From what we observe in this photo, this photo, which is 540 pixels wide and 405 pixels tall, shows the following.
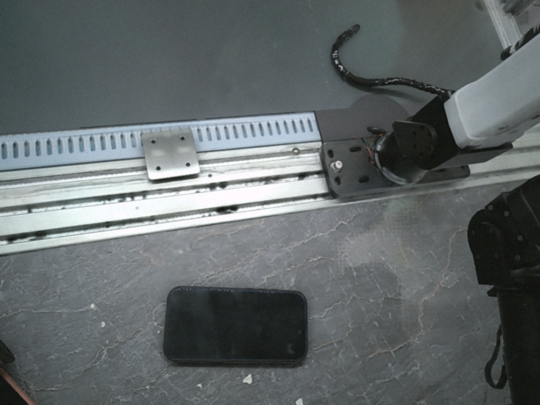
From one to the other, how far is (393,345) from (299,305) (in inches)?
4.85

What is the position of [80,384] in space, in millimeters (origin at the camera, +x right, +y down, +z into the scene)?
(-181, 174, 423)

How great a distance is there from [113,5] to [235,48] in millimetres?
159

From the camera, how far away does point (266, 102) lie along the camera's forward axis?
1.842 feet

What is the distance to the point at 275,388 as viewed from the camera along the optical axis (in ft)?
1.519

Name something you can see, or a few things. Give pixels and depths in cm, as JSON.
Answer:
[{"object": "metal plate", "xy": [169, 151], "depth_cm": 50.6}, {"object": "black phone case", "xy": [263, 361], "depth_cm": 45.7}]

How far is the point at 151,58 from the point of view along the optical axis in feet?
1.779

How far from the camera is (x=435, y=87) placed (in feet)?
1.937

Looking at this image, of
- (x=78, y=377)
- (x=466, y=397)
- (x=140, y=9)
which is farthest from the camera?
(x=140, y=9)

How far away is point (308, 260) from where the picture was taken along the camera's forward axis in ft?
1.695

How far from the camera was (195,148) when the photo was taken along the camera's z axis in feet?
1.688

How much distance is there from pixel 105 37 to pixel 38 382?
389 millimetres

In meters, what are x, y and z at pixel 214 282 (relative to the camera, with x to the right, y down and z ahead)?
(-0.061, 0.088, 0.483)

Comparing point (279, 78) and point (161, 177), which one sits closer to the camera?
point (161, 177)

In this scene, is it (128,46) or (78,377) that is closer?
(78,377)

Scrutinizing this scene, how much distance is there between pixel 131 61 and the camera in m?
0.535

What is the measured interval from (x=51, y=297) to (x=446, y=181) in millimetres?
486

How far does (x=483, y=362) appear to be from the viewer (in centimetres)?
52.8
